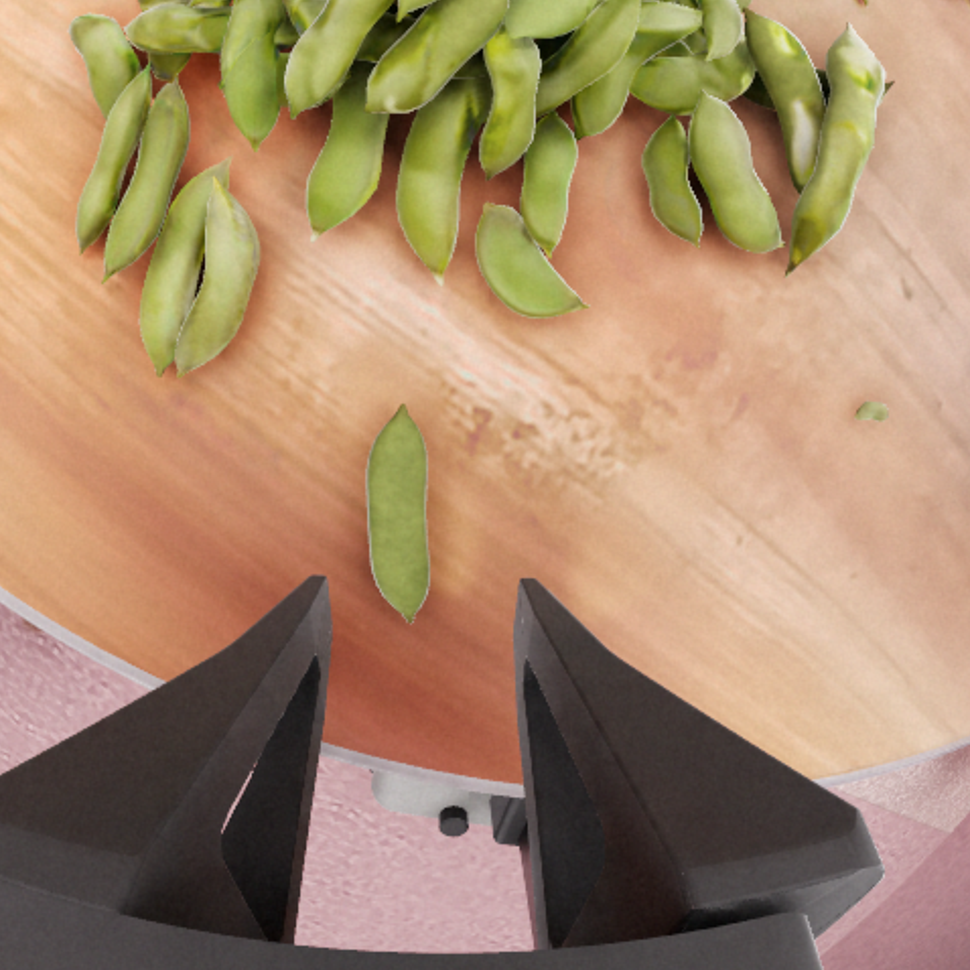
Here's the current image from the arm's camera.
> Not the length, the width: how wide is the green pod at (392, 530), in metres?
~0.013 m
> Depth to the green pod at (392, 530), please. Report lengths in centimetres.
~14.1 cm
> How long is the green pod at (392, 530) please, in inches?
~1.8 in
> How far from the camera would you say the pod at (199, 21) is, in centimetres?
~10.9 cm
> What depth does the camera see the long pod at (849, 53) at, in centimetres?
~10.6 cm
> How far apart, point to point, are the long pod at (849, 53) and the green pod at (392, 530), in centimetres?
~14.8 cm
